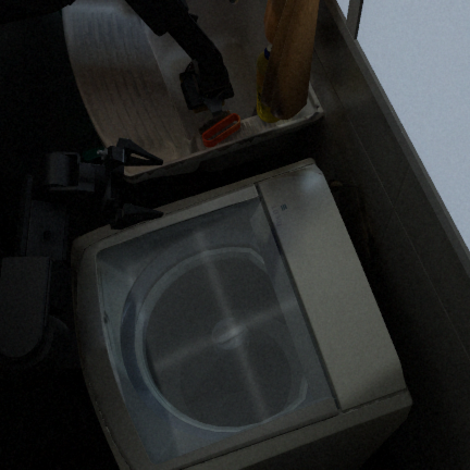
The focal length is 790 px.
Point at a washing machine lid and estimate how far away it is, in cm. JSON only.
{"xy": [169, 337], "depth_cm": 153.8}
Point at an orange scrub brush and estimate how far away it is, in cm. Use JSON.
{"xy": [223, 122], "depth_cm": 175.5}
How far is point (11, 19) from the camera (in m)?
1.566
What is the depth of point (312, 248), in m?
1.550
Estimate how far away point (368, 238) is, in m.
1.797
